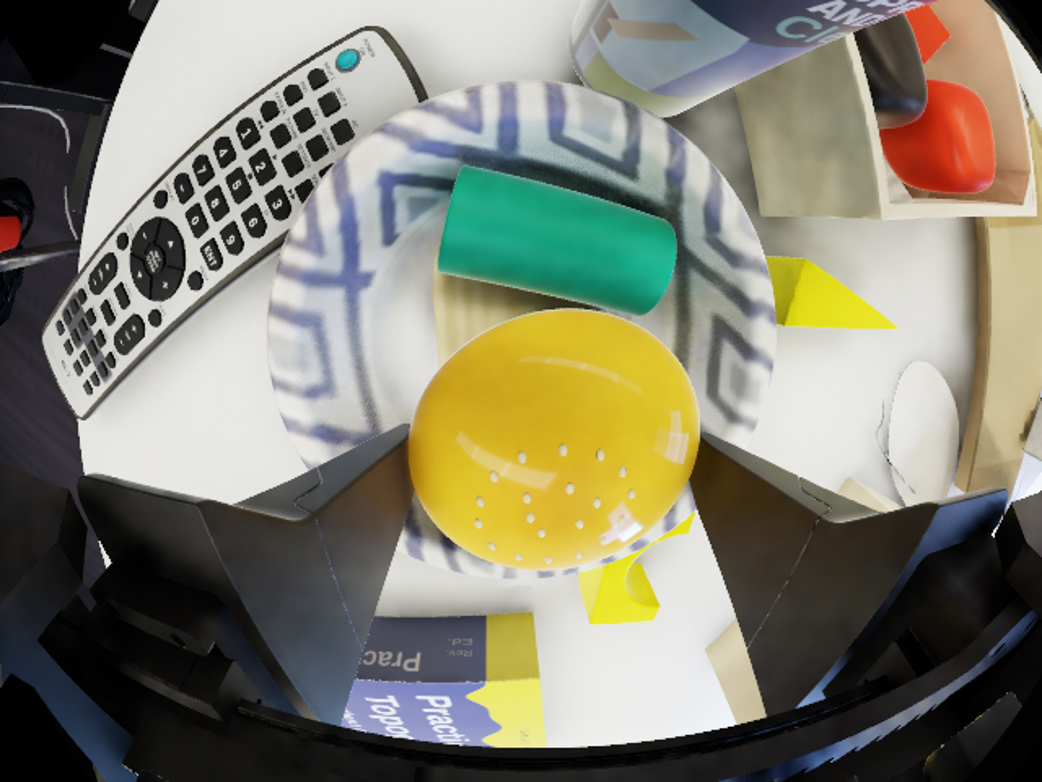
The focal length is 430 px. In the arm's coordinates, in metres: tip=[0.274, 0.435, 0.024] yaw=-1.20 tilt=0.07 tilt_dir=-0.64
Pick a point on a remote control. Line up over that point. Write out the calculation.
Remote control: at (173, 253)
Going straight down, the gripper lands at: (538, 399)
Gap right in the image ~ -0.124 m
Gap up in the image ~ 0.054 m
Image right, in the arm's axes = (cos(yaw), sin(yaw)) = (cos(-1.20), sin(-1.20)) = (0.362, -0.932)
Image up, in the arm's axes = (-sin(yaw), cos(yaw)) = (0.932, 0.362)
Move = gap right * image right + gap up * image up = -0.124 * (0.362, -0.932) + 0.054 * (0.932, 0.362) = (0.005, 0.135) m
Target = tip + move = (0.274, 0.435) + (0.005, 0.135) = (0.279, 0.570) m
Length of the move = sqrt(0.005**2 + 0.135**2) = 0.135 m
Lined up before the move (within 0.02 m)? 0.135 >= 0.02, so no
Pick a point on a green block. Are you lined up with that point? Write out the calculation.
Green block: at (529, 217)
Going straight down, the gripper lands at: (538, 399)
Gap right in the image ~ -0.008 m
Gap up in the image ~ 0.058 m
Image right, in the arm's axes = (cos(yaw), sin(yaw)) = (cos(-1.20), sin(-1.20)) = (0.362, -0.932)
Image up, in the arm's axes = (-sin(yaw), cos(yaw)) = (0.932, 0.362)
Move = gap right * image right + gap up * image up = -0.008 * (0.362, -0.932) + 0.058 * (0.932, 0.362) = (0.051, 0.028) m
Target = tip + move = (0.274, 0.435) + (0.051, 0.028) = (0.325, 0.463) m
Length of the move = sqrt(0.051**2 + 0.028**2) = 0.058 m
Lined up (within 0.02 m)? 0.058 >= 0.02, so no
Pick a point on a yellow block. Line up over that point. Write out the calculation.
Yellow block: at (801, 292)
Going straight down, the gripper lands at: (538, 399)
Gap right in the image ~ 0.082 m
Gap up in the image ~ 0.045 m
Image right, in the arm's axes = (cos(yaw), sin(yaw)) = (cos(-1.20), sin(-1.20)) = (0.362, -0.932)
Image up, in the arm's axes = (-sin(yaw), cos(yaw)) = (0.932, 0.362)
Move = gap right * image right + gap up * image up = 0.082 * (0.362, -0.932) + 0.045 * (0.932, 0.362) = (0.072, -0.060) m
Target = tip + move = (0.274, 0.435) + (0.072, -0.060) = (0.346, 0.375) m
Length of the move = sqrt(0.072**2 + (-0.060)**2) = 0.094 m
Lined up before the move (within 0.02 m)? 0.094 >= 0.02, so no
